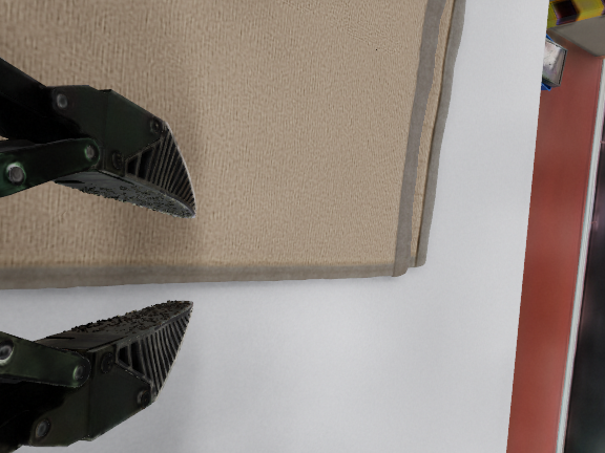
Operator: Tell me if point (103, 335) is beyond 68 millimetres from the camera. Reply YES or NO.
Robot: YES
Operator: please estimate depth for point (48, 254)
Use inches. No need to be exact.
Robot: 8 inches
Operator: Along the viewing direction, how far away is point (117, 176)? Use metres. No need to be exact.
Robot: 0.14 metres
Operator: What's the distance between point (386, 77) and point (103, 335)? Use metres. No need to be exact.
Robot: 0.26 metres
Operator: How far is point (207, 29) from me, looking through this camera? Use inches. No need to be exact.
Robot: 9 inches
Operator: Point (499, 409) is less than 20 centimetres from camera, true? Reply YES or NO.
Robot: NO
